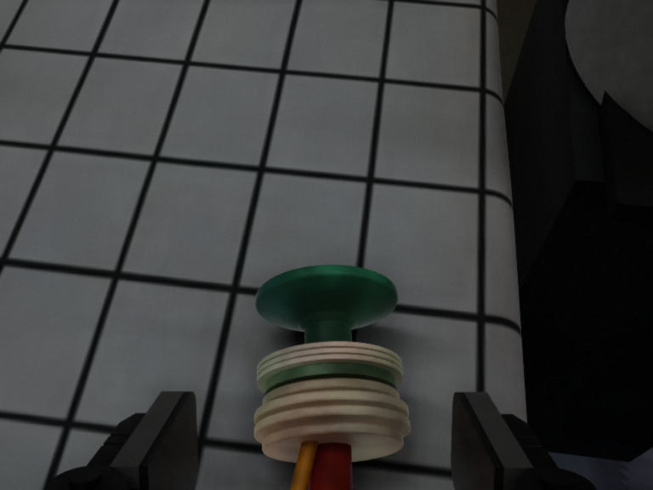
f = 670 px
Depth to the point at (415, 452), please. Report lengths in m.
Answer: Depth: 0.184 m.
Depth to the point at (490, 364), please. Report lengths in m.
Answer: Depth: 0.197 m.
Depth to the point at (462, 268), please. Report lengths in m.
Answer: Depth: 0.214 m.
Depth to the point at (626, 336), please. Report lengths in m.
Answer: Depth: 0.331 m.
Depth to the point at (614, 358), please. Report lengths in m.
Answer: Depth: 0.354 m.
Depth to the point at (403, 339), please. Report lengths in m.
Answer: Depth: 0.202 m.
